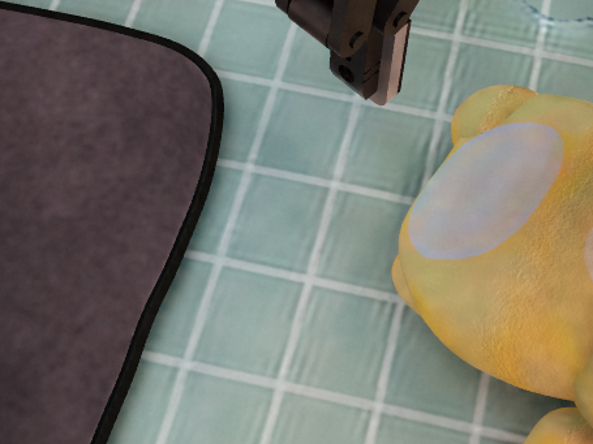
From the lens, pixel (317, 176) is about 46.8 cm away.
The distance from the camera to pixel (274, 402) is 41.6 cm.
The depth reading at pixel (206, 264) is 44.6 cm.
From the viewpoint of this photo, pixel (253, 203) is 46.1 cm away.
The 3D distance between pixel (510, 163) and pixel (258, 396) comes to 13.4 cm.
